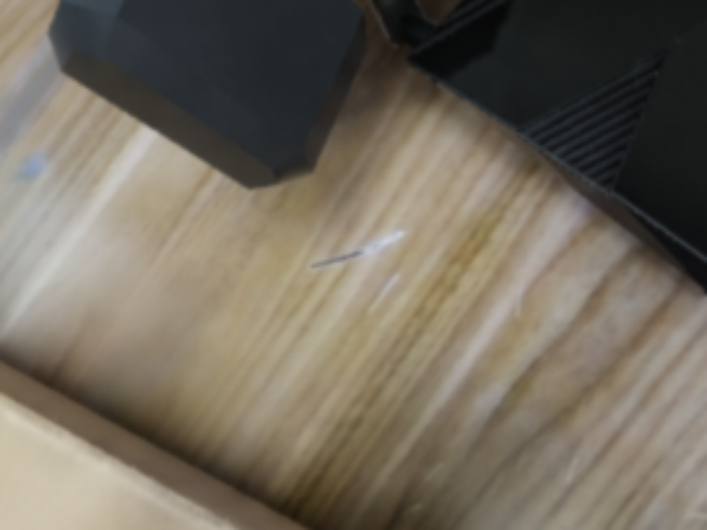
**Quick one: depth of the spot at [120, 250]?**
Roughly 241 millimetres.

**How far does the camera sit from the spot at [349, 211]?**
Roughly 233 millimetres.

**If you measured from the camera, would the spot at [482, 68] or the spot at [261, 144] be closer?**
The spot at [261, 144].

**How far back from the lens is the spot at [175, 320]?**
Roughly 225 millimetres.

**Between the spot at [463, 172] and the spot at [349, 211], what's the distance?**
Roughly 46 millimetres.

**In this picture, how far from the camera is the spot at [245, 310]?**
Roughly 223 millimetres.

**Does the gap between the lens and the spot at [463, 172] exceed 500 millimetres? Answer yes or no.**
No.

